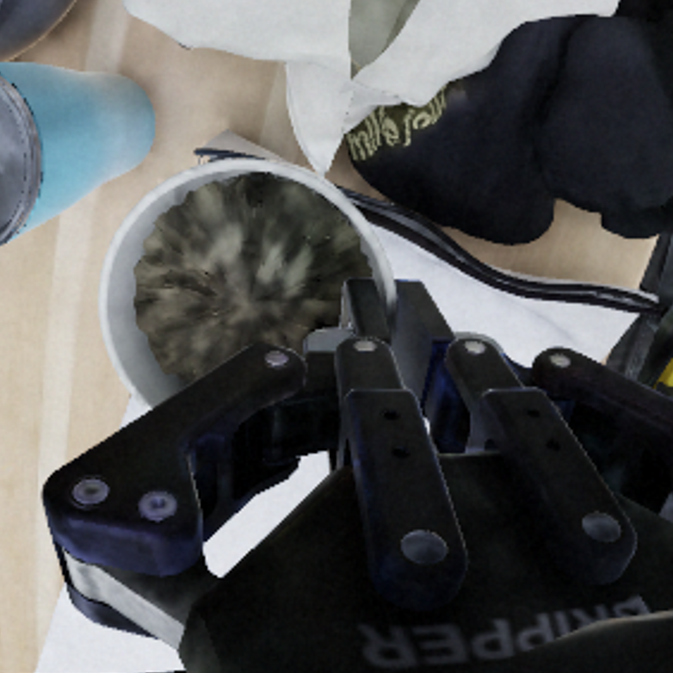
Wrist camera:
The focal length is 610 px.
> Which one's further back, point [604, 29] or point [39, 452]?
Point [39, 452].
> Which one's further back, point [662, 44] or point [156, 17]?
Point [662, 44].
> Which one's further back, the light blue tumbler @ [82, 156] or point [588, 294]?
Point [588, 294].
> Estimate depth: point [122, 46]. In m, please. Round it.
0.36 m.
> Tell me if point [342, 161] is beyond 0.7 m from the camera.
No.
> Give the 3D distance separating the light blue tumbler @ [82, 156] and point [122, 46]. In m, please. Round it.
0.15 m.
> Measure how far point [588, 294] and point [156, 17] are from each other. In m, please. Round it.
0.28 m.
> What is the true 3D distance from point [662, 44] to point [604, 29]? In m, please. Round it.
0.04 m.
